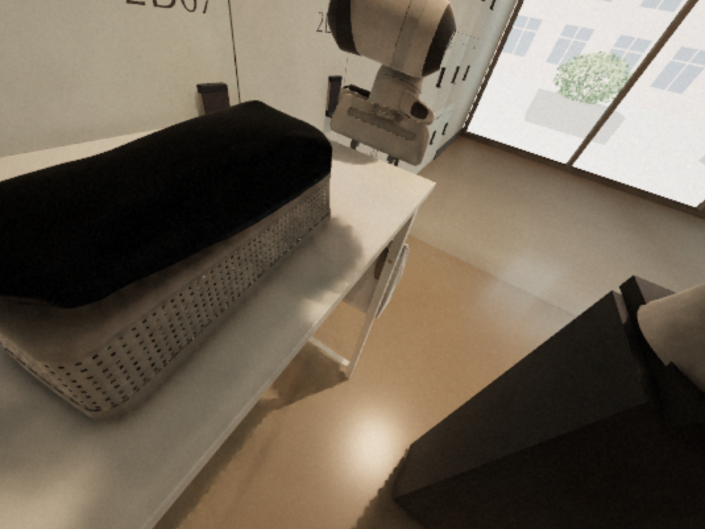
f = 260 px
Q: From the camera, how far is the black pencil case located at (120, 227)?
1: 240 millimeters
2: 55 millimeters
3: 115 millimeters
4: 27 millimeters
A: 3
Q: Would you say point (667, 341) sits under 100 millimeters away from the camera?
1: Yes
2: No
A: 2
Q: Is point (181, 424) or point (287, 11) the nearer one?
1: point (181, 424)
2: point (287, 11)
A: 1
Q: Find which of point (214, 143) and point (515, 465) lies farther from the camera.
1: point (515, 465)
2: point (214, 143)
A: 1
Q: 200 millimeters: is point (86, 74) farther than that from the camera?
1: No
2: Yes
A: 2
Q: Guess how far point (559, 364) is from the lens.
1: 172 millimeters
2: 1257 millimeters
3: 648 millimeters
4: 334 millimeters
A: 4
